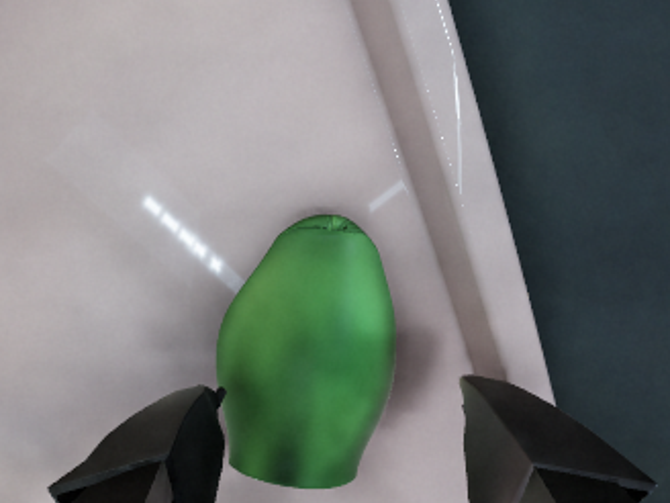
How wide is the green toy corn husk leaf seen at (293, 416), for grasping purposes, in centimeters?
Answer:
3.4 centimeters.
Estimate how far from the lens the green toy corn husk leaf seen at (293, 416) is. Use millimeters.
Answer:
121 millimeters.
